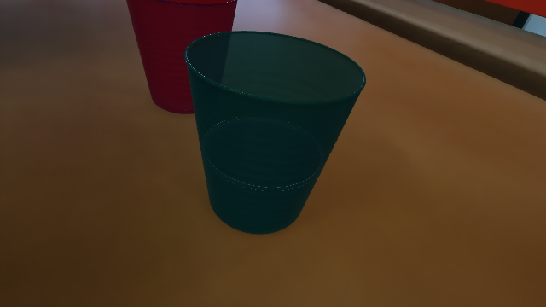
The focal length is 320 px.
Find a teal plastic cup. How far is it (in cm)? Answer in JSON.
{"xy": [264, 118], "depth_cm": 10.9}
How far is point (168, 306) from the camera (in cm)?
12.8
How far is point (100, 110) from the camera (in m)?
0.234
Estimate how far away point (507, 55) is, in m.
0.420
